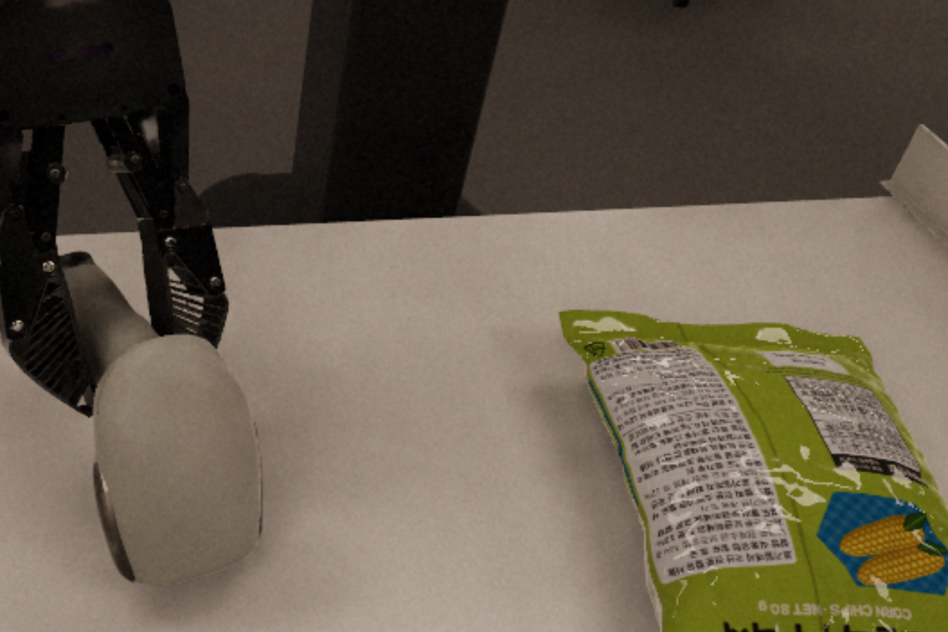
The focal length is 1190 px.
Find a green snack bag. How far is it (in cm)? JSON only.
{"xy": [806, 602], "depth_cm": 47.7}
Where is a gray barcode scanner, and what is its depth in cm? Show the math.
Position in the image: (186, 433)
Endpoints: (93, 422), (246, 399)
Size in the image = √((246 − 93)² + (422 − 399)²) = 155 px
Physical size ≈ 6.1 cm
Distance from the camera = focal length × physical size / size in the image = 1190 × 6.1 / 155 = 46.8 cm
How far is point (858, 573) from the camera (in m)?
0.484
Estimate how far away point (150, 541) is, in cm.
46.8
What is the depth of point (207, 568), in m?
0.485
